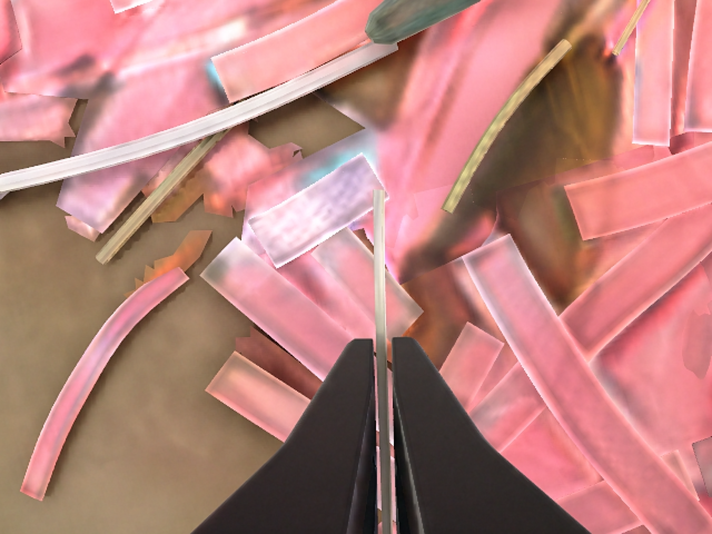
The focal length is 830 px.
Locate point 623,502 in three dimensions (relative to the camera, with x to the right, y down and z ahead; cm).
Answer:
(6.3, 5.6, 19.6)

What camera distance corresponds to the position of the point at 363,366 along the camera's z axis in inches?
3.83

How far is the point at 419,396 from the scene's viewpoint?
0.087 m

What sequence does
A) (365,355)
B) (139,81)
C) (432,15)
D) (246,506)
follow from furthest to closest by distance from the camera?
(139,81) > (432,15) > (365,355) > (246,506)

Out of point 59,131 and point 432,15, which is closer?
point 432,15

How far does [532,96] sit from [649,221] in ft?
0.137

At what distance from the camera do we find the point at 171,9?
208 millimetres

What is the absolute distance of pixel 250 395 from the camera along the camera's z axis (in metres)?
0.196

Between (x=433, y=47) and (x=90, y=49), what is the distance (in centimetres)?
8.6

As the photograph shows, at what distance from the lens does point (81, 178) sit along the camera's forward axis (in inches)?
8.21

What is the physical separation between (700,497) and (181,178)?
5.84 inches

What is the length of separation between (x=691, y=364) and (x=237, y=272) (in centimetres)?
11.3

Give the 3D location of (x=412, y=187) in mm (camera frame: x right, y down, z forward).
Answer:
(14, -20, 204)

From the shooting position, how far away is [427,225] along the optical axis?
0.667 ft

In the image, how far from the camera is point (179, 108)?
0.681ft

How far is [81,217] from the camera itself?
0.683ft

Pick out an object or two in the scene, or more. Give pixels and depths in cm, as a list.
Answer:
- pink strip [79, 381]: 20.5 cm
- thin off-white strip [379, 314]: 11.2 cm
- long white tube [59, 169]: 19.9 cm
- thin straight stick [630, 25]: 19.8 cm

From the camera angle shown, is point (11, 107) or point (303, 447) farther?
point (11, 107)
